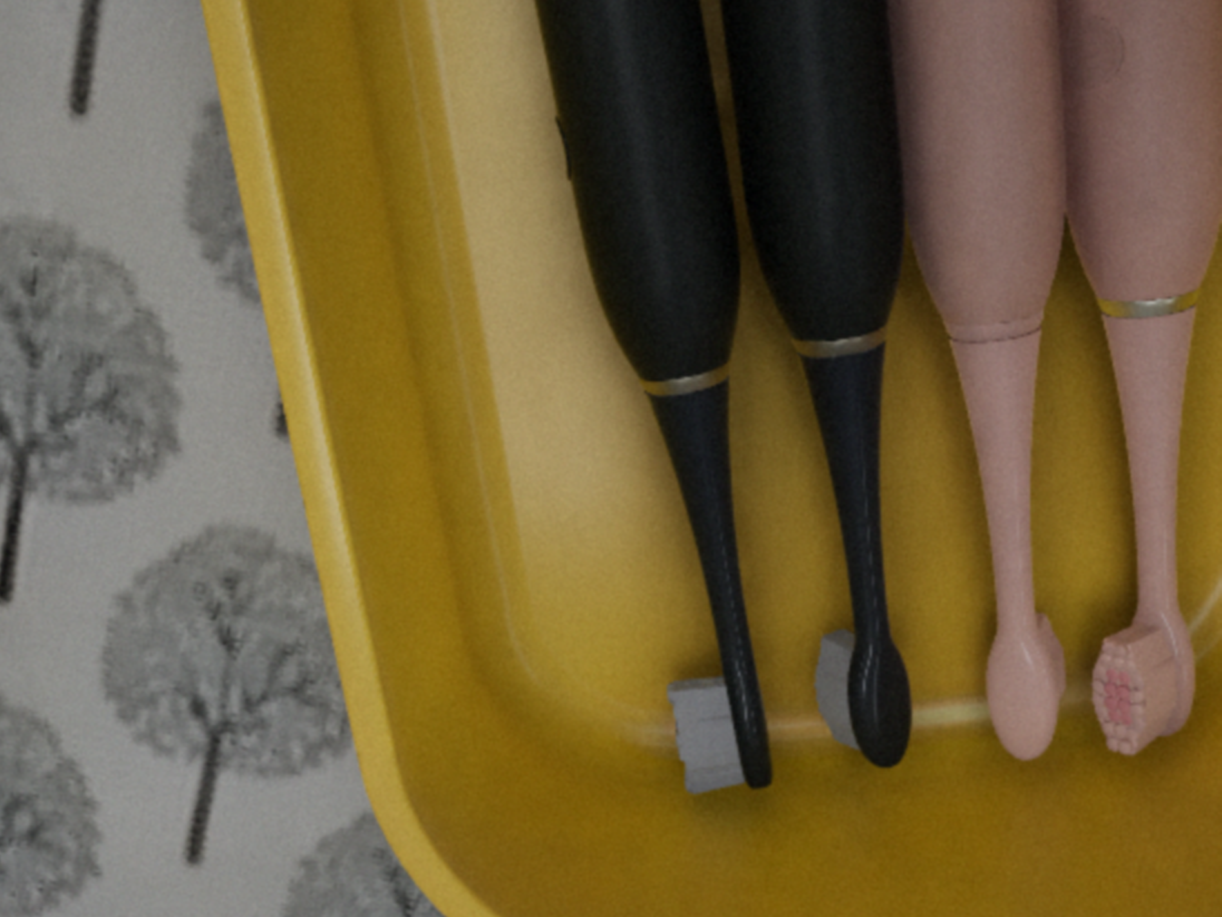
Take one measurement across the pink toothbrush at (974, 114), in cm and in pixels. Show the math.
True size ≈ 2.3 cm
Edges: (899, 119), (1063, 109)
Apparent size = √((1063 - 899)² + (119 - 109)²) = 164 px
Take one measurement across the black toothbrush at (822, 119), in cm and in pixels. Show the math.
True size ≈ 2.4 cm
Edges: (736, 128), (898, 113)
Apparent size = √((898 - 736)² + (128 - 113)²) = 163 px
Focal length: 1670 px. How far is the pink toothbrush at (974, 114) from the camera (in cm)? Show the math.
Distance from the camera = focal length · true size / apparent size = 1670 · 2.3 / 164 = 23.4 cm
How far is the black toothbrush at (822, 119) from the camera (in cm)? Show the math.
Distance from the camera = focal length · true size / apparent size = 1670 · 2.4 / 163 = 24.6 cm
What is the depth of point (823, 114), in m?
0.24
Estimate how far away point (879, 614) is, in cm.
27.8
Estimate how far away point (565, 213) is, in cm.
27.5
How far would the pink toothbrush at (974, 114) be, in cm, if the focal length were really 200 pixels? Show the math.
Distance from the camera = focal length · true size / apparent size = 200 · 2.3 / 164 = 2.8 cm
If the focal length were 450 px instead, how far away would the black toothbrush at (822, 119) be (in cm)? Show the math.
Distance from the camera = focal length · true size / apparent size = 450 · 2.4 / 163 = 6.6 cm
